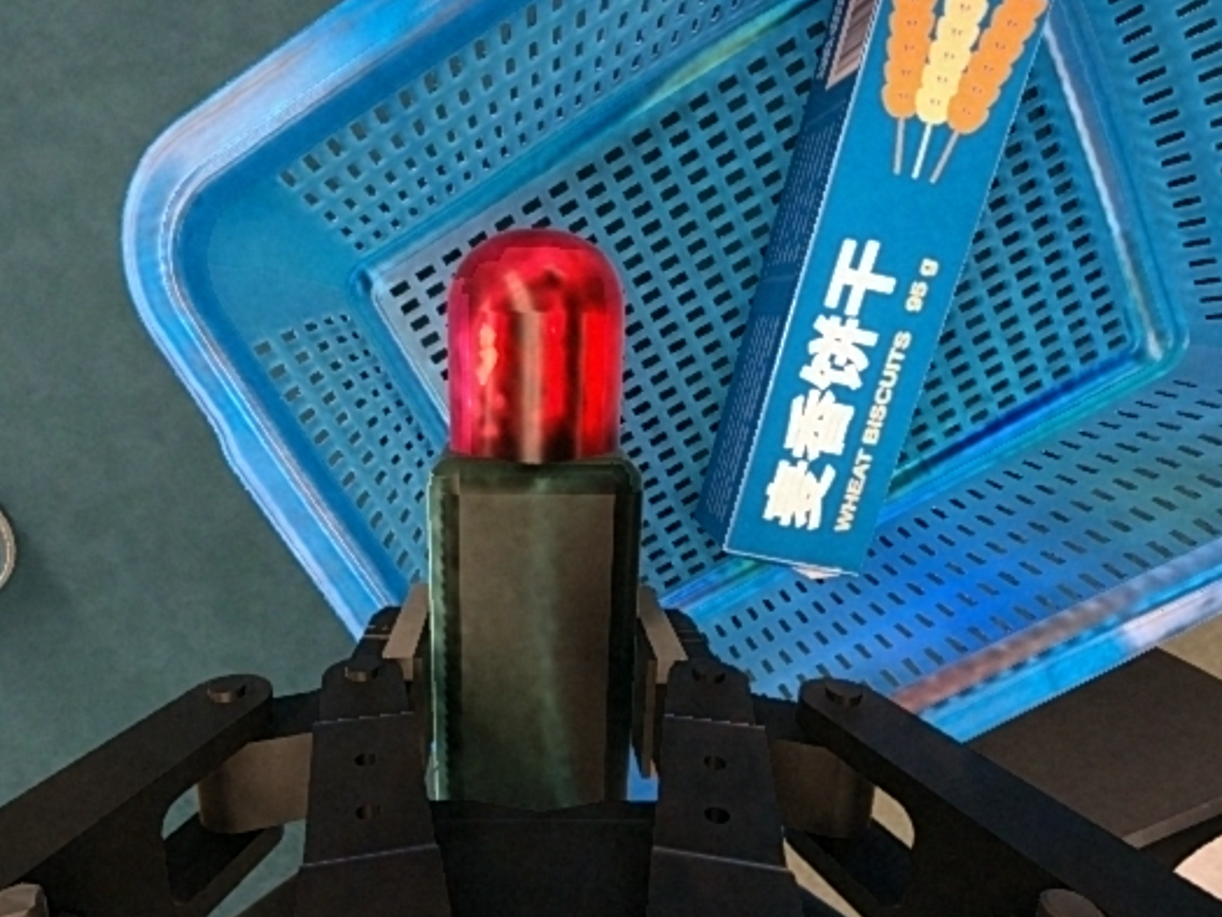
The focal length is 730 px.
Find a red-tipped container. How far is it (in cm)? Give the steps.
Location: (558, 598)
Endpoints: (431, 624), (636, 632)
Apparent span = sqrt((636 - 431)^2 + (632 - 624)^2) = 205 px
Real span: about 3.5 cm
Distance from the camera = focal length * real span / apparent span = 730 * 3.5 / 205 = 12.5 cm
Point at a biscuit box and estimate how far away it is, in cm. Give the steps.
Location: (910, 120)
Endpoints: (779, 204), (962, 266)
Apparent span = sqrt((962 - 779)^2 + (266 - 204)^2) = 193 px
Real span: about 6.7 cm
Distance from the camera = focal length * real span / apparent span = 730 * 6.7 / 193 = 25.3 cm
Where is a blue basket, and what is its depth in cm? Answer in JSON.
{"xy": [208, 215], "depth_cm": 19.0}
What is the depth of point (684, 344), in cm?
29.6
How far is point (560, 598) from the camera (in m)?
0.121
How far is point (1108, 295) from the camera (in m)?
0.290
